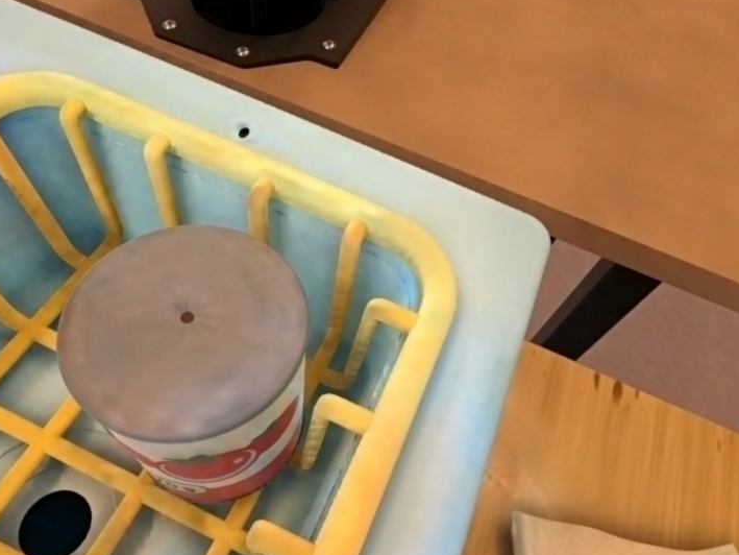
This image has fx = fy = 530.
The distance between the lens and the yellow dish rack at <296, 189> is thirteen centimetres.
Between the tomato can at <216, 329> and the surface at <179, 532>, the more distant from the lens is the surface at <179, 532>.
Along the depth axis, the surface at <220, 99> lies beyond the surface at <269, 291> by five centimetres.
The surface at <625, 2> appears at a camera distance of forty-two centimetres.
The surface at <166, 460> lies at roughly ten centimetres from the camera.
In camera coordinates, the surface at <323, 153> has a depth of fifteen centimetres.
Seen from the camera, the surface at <441, 155> lies at a depth of thirty centimetres.
In the real scene, the yellow dish rack at <296, 189> and the tomato can at <216, 329> are separated by five centimetres, point to point.
